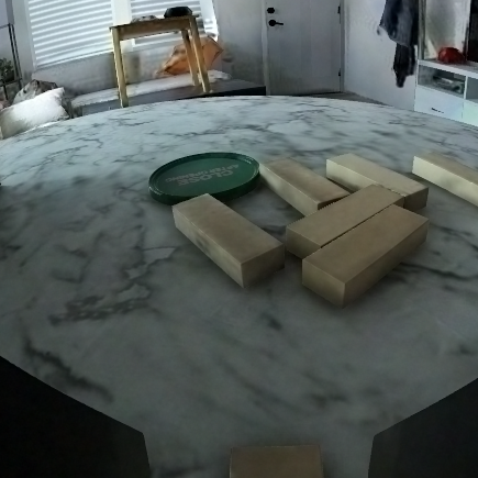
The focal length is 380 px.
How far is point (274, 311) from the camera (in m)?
0.16
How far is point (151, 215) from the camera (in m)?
0.24
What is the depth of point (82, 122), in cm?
50.6
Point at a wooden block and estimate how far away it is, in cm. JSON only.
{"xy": [224, 247], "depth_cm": 17.6}
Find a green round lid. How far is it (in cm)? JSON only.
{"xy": [189, 174], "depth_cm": 28.2}
